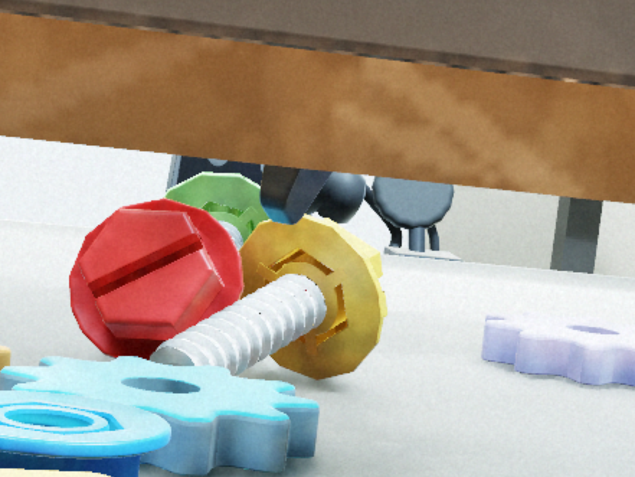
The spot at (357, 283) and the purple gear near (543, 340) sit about 7.0 cm from each other.
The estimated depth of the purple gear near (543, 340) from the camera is 45.2 cm.
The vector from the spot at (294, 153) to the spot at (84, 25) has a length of 2.6 cm.
